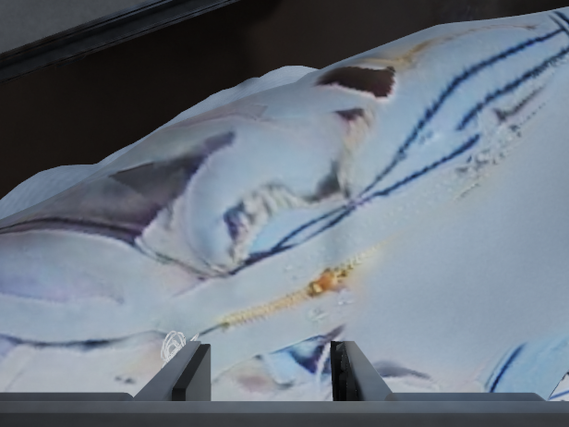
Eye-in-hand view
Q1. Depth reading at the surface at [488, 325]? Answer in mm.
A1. 230

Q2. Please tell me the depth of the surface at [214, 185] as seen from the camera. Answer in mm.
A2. 219

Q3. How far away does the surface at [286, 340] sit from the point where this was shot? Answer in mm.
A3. 227

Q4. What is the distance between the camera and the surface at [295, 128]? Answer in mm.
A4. 221

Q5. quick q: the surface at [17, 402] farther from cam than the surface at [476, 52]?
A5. nope

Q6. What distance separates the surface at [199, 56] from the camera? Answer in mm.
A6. 968

